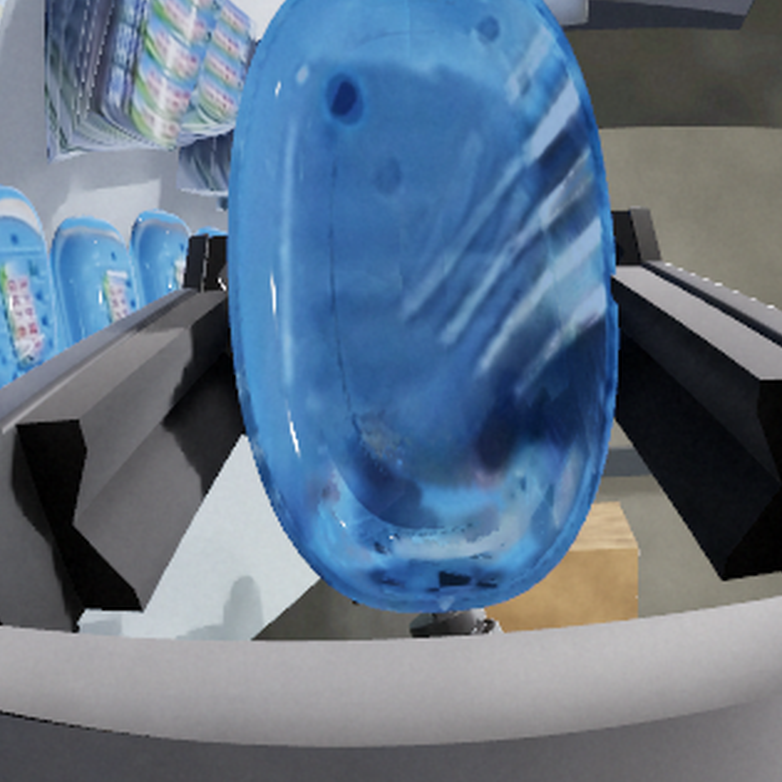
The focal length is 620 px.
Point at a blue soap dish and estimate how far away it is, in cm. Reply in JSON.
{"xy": [430, 472], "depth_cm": 11.1}
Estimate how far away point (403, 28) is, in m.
0.10
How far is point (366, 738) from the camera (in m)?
0.02
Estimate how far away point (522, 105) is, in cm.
10.3
